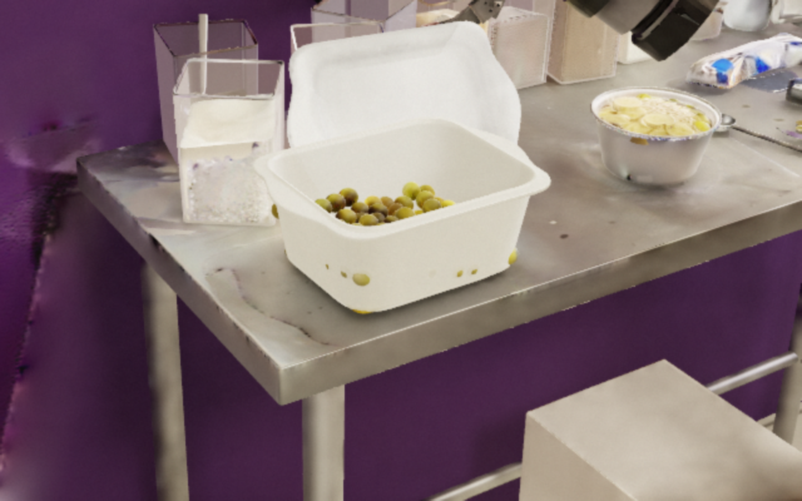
I need the width of the white plastic grape container at pixel (494, 201). Give it in inches. Reply in plain English. roughly 9.6in
